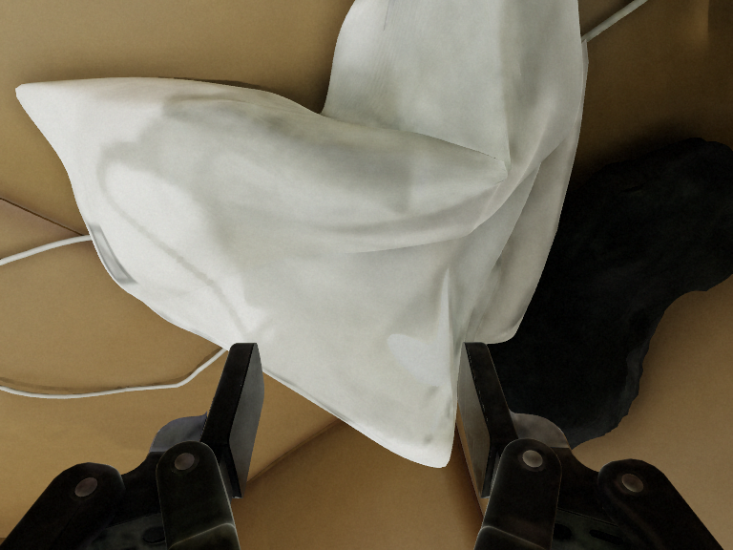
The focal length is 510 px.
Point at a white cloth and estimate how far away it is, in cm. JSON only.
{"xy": [366, 240], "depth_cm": 18.5}
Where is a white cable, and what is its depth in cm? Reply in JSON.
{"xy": [219, 354], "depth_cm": 42.1}
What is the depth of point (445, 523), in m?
0.449
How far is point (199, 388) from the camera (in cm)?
49.5
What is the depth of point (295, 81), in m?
0.237
